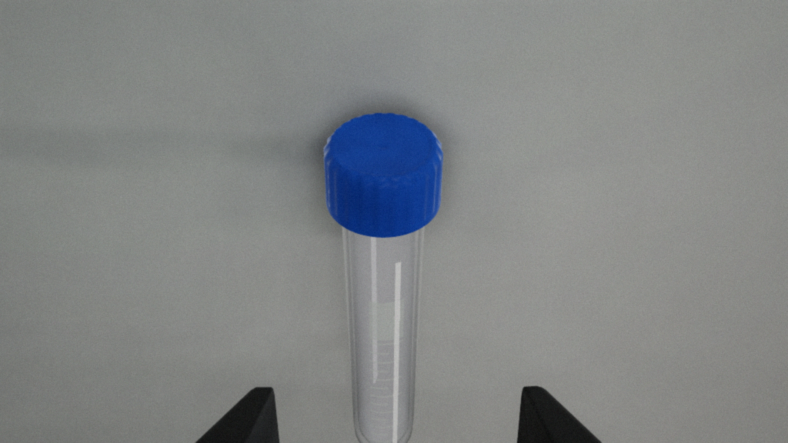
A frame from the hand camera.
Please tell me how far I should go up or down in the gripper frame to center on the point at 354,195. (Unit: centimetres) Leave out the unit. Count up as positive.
2.4
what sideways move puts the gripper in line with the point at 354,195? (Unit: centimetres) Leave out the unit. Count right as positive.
-0.7
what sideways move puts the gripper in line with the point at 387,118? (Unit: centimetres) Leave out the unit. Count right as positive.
-0.2
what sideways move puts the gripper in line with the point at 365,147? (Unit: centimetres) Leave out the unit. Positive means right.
-0.6
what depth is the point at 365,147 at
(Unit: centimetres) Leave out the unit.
13.3
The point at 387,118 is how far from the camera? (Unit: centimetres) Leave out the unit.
13.9
